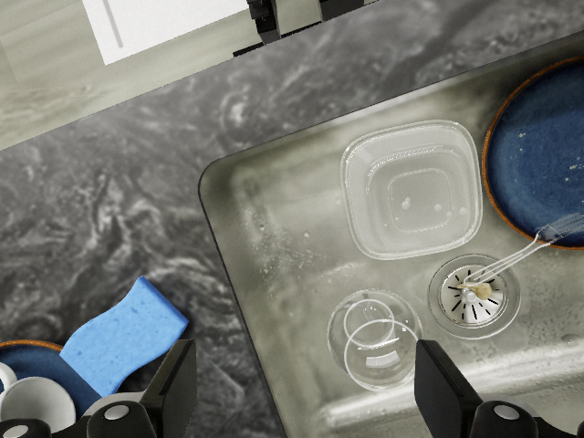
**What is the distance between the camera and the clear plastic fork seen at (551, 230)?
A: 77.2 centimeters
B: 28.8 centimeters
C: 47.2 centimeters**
C

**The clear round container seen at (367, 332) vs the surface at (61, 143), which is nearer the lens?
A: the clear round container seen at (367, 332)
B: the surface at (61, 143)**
B

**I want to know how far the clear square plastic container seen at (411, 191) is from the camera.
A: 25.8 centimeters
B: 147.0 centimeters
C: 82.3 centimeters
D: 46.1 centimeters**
D

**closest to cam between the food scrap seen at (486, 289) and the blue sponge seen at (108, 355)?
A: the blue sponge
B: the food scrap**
A

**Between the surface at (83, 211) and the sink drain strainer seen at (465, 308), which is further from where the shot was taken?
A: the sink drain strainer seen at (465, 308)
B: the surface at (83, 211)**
A

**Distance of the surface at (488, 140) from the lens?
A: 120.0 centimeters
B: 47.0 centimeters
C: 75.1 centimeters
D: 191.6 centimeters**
B

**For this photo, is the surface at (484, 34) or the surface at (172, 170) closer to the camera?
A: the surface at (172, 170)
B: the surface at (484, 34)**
B

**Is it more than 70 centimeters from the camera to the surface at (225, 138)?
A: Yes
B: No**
B

